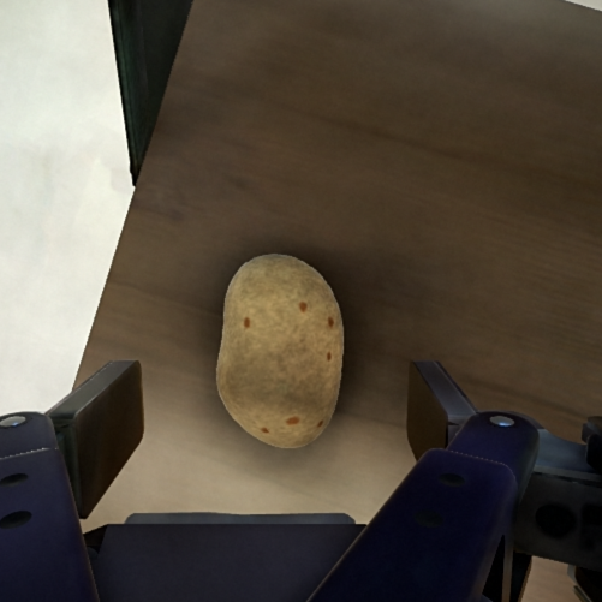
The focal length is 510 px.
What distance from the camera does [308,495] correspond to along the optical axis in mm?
182

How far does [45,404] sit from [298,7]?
0.884m

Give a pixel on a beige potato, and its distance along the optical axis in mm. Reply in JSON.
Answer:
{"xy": [301, 346], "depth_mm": 148}

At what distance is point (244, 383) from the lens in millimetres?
148

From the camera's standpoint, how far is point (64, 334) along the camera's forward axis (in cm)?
89.1

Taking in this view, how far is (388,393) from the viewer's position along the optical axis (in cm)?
18.1

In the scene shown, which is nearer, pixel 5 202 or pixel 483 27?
pixel 483 27

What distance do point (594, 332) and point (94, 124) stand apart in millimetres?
908

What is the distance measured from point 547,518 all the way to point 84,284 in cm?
91.0

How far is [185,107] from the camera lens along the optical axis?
0.596 feet

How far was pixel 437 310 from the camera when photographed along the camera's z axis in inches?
7.11

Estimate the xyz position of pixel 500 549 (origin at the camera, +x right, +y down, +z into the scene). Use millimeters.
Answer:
(24, 30, 63)

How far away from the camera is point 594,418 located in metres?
0.085

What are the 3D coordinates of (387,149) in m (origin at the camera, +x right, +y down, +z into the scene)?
(0.031, -0.055, 0.180)

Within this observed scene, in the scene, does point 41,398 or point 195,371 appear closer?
point 195,371

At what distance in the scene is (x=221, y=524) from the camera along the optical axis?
0.212 feet

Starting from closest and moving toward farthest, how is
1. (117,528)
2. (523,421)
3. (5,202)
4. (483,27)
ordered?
(117,528)
(523,421)
(483,27)
(5,202)

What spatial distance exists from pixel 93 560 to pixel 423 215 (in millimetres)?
152
